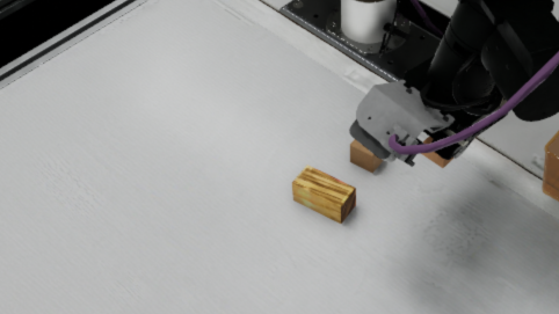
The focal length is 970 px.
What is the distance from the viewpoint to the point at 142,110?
110.4 centimetres

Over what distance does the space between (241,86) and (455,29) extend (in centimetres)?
38.6

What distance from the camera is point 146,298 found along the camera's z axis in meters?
0.94

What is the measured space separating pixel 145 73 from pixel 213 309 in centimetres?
33.7

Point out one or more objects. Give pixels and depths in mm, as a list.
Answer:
- striped wood block (324, 191): 974 mm

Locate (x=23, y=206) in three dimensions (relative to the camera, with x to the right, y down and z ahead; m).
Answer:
(-0.262, 0.051, 1.024)

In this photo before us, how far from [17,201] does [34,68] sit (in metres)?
0.21

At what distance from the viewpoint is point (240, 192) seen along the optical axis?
3.338 feet

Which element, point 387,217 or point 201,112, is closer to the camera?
point 387,217

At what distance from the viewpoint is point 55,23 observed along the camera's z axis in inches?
56.98

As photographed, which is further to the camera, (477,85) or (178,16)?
(178,16)

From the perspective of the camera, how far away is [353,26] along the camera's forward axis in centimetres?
111.9

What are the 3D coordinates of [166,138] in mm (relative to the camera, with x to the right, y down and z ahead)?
(-123, -21, 1074)

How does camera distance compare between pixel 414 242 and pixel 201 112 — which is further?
pixel 201 112

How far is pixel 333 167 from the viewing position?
1.03 metres

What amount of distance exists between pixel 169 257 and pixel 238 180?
0.376 feet

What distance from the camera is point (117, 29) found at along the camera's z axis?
47.08 inches

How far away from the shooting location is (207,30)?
118.5 cm
